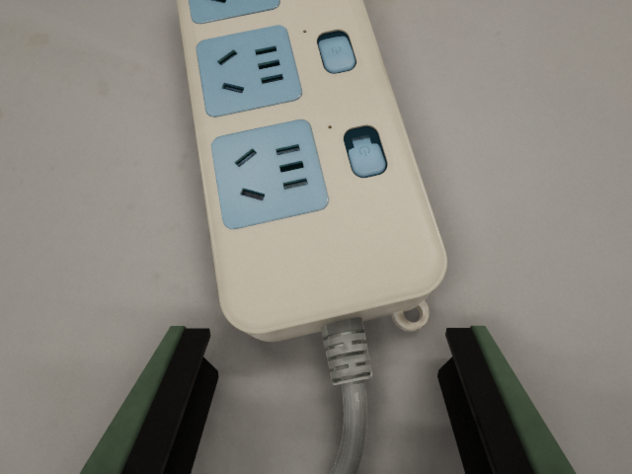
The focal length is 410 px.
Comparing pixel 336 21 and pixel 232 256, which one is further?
pixel 336 21

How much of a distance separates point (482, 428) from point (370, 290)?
0.146 ft

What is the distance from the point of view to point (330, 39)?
151 millimetres

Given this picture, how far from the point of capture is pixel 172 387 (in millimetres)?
107

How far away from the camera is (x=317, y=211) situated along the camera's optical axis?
5.05 inches

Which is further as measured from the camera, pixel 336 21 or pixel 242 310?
pixel 336 21

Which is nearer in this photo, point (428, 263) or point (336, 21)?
point (428, 263)

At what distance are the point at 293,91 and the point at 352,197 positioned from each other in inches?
1.76

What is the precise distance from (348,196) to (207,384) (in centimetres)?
7.3

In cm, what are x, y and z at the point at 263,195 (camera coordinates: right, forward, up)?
(-1.7, 13.3, 1.4)

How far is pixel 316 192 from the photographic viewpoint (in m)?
0.13

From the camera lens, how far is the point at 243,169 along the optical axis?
0.440ft

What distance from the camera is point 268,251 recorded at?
0.12 m

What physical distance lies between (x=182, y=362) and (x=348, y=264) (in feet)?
0.18

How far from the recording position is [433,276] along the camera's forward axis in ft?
0.40

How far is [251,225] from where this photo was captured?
0.420 ft

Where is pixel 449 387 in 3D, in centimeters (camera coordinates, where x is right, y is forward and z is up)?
(4.1, 12.4, -4.6)
